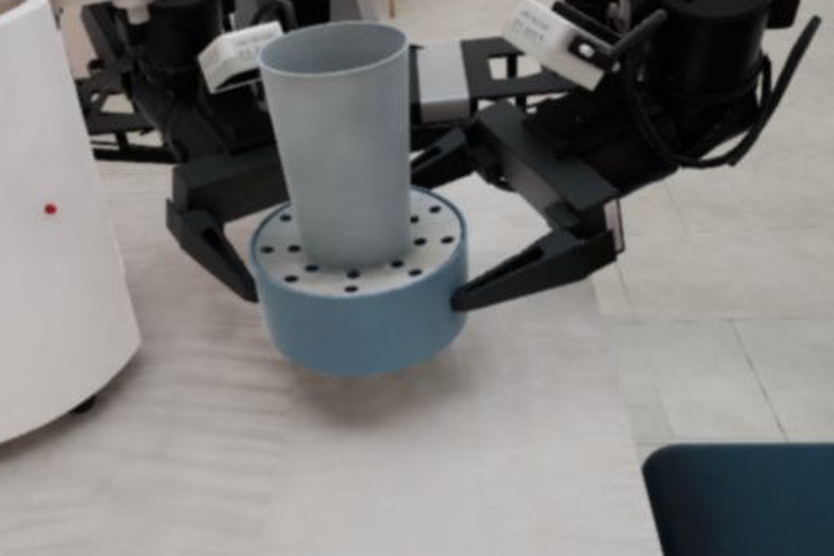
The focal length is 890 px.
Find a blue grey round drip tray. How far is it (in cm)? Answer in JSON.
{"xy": [324, 319], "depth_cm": 44.0}
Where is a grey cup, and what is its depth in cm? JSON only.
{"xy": [342, 89], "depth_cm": 40.3}
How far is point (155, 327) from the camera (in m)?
0.595
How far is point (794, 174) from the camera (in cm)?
208.7
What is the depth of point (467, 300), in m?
0.453
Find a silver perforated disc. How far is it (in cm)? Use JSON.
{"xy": [451, 226], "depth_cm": 47.9}
